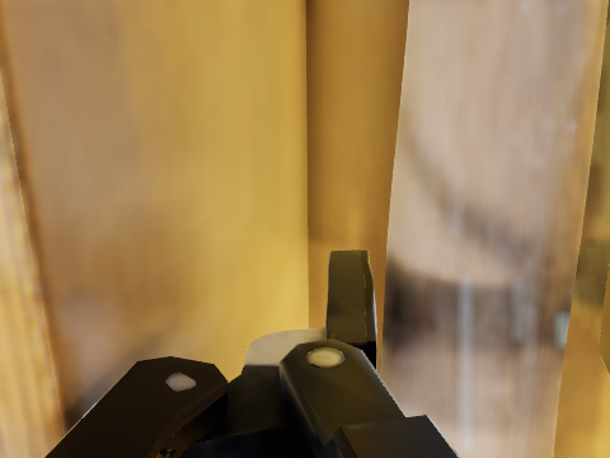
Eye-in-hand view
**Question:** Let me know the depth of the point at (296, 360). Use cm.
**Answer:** 12.2

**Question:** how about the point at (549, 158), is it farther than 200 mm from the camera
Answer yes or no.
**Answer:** no

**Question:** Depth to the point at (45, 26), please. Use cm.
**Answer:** 9.9

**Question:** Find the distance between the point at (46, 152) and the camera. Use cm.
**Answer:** 10.3

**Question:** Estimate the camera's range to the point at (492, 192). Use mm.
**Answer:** 136

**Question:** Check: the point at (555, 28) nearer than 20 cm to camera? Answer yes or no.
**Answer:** yes

